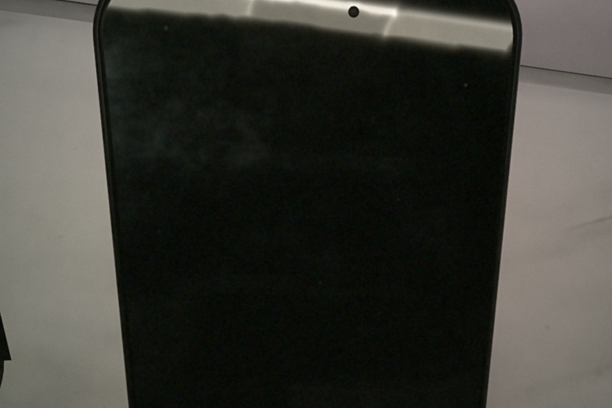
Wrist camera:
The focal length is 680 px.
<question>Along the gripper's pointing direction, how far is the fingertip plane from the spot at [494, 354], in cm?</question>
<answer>About 12 cm</answer>
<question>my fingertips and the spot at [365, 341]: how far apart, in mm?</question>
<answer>About 36 mm</answer>
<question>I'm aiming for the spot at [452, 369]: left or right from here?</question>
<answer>Right</answer>
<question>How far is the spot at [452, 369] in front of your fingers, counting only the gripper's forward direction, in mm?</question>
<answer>About 26 mm</answer>
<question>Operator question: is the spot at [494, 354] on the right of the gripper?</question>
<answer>Yes</answer>
